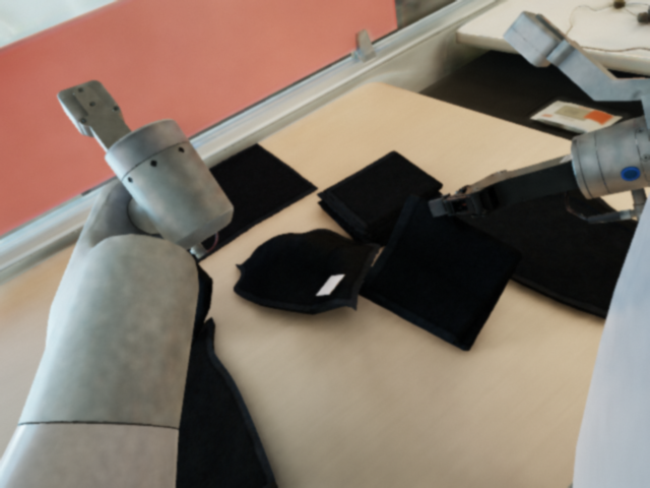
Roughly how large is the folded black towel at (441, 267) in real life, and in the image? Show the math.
Real size ~ 15.1 cm
Edges: (389, 239), (498, 298)
Size in pixels = sqrt((498 - 389)**2 + (298 - 239)**2) = 124 px
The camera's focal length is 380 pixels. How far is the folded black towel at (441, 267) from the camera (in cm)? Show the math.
Distance from the camera = focal length * real size / size in pixels = 380 * 15.1 / 124 = 46.3 cm
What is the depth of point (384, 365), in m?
0.480
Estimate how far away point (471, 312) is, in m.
0.458
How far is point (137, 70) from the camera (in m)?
0.824
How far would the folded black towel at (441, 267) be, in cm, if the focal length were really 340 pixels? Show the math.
Distance from the camera = focal length * real size / size in pixels = 340 * 15.1 / 124 = 41.4 cm
